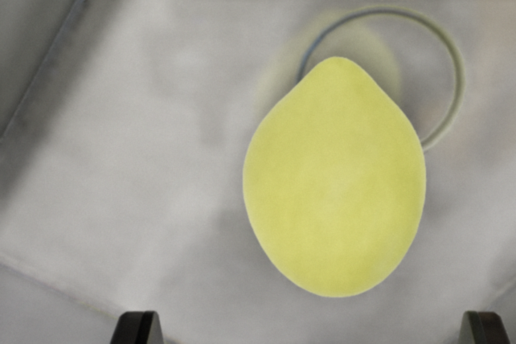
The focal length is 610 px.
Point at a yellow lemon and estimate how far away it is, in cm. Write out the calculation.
Location: (305, 198)
Edges: (267, 115), (404, 255)
Span in pixels = sqrt((404 - 267)**2 + (255 - 115)**2) = 196 px
Physical span ~ 4.1 cm
Depth = focal length * physical span / span in pixels = 610 * 4.1 / 196 = 12.8 cm
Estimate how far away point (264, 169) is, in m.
0.124
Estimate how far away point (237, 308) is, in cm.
18.3
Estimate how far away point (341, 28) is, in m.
0.140
